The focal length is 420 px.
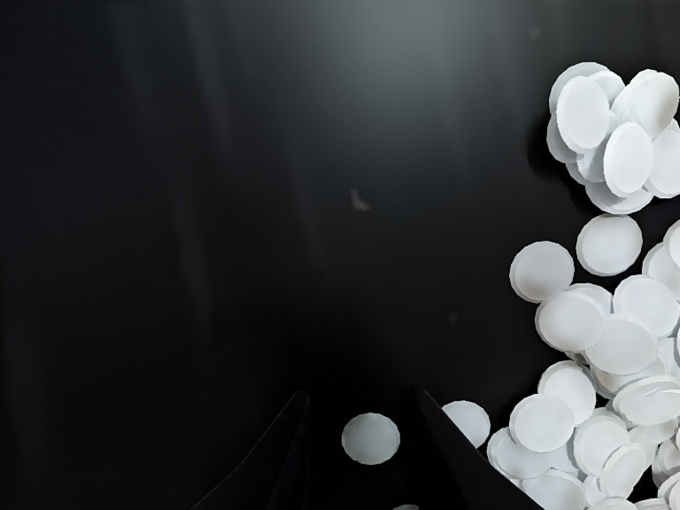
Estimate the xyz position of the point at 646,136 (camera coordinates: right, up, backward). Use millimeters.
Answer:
(66, 25, -91)

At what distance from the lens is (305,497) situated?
3.73 inches

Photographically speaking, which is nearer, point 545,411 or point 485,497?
point 485,497

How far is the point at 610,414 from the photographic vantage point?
10.8cm

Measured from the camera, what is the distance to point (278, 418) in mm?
88

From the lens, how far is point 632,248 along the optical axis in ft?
0.33

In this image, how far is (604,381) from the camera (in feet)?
0.34

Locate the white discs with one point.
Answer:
[627,164]

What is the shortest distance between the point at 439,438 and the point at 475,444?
43mm

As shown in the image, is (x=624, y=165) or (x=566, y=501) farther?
(x=566, y=501)

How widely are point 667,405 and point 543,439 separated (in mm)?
31

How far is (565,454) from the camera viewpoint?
11.0 centimetres

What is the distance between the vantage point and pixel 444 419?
8.6cm

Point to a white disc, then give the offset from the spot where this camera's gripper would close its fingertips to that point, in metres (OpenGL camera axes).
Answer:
(375, 434), offset (0.004, -0.009, -0.006)

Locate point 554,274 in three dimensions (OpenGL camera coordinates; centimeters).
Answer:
(5.3, -0.5, -10.4)

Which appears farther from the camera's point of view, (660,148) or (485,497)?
(660,148)

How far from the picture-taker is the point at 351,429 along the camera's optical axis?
0.370ft

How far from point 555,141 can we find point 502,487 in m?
0.07

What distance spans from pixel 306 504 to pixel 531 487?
6.1 cm
